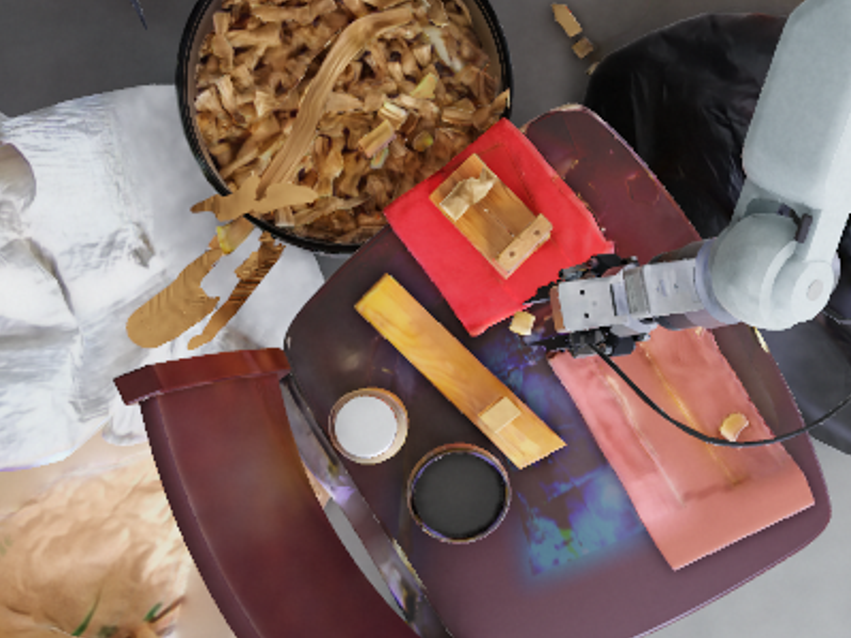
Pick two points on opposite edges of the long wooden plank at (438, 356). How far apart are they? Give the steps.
Actual span ≈ 22.5 cm
Edges: (370, 290), (542, 456)
Span in pixels = sqrt((542 - 370)^2 + (456 - 290)^2) = 239 px
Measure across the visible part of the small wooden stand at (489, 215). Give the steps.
Actual span ≈ 6.1 cm
Edges: (467, 237), (513, 193)
Span in pixels = sqrt((513 - 467)^2 + (237 - 193)^2) = 64 px
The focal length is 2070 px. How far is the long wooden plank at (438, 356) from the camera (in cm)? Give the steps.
Distance from the camera = focal length * actual span / span in pixels = 2070 * 22.5 / 239 = 194.9 cm
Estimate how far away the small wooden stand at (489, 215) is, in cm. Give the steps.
Distance from the camera = focal length * actual span / span in pixels = 2070 * 6.1 / 64 = 197.3 cm
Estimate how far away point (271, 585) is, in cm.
156.6
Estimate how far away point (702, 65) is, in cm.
228.5
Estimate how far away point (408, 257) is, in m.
1.965
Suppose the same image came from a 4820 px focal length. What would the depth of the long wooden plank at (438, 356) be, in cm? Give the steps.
Distance from the camera = focal length * actual span / span in pixels = 4820 * 22.5 / 239 = 453.8 cm
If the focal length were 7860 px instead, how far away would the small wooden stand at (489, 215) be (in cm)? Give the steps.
Distance from the camera = focal length * actual span / span in pixels = 7860 * 6.1 / 64 = 749.2 cm
